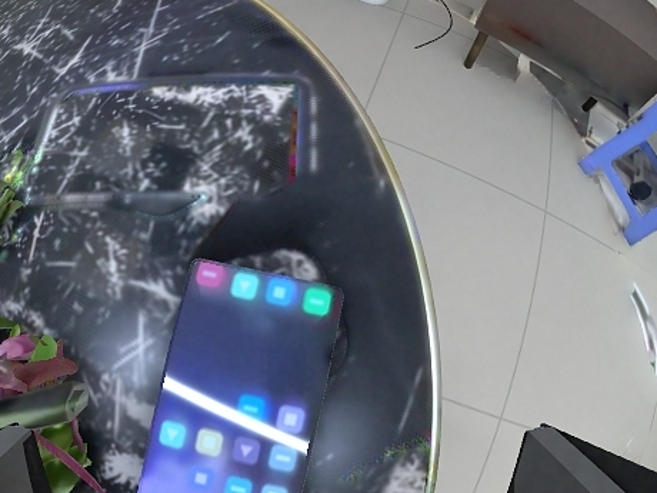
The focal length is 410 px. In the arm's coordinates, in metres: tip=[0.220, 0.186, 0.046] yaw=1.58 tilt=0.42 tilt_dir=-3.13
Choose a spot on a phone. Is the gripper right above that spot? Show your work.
Phone: at (197, 480)
Spot straight below the gripper: (281, 423)
Offset right in the image ≈ -0.033 m
Offset up in the image ≈ -0.025 m
Image right, in the arm's axes = (cos(yaw), sin(yaw)) = (cos(1.58), sin(1.58)) = (-0.009, 1.000)
Image up, in the arm's axes = (-sin(yaw), cos(yaw)) = (-1.000, -0.009)
Move = offset right × image right + offset up × image up = -0.033 × (-0.009, 1.000) + (-0.025) × (-1.000, -0.009) = (0.025, -0.033) m
New position = tip + move = (0.220, 0.186) + (0.025, -0.033) = (0.245, 0.153) m
Distance to move = √(0.025² + (-0.033)²) = 0.041 m
Lined up (within 0.02 m)? 0.041 ≥ 0.02, so no
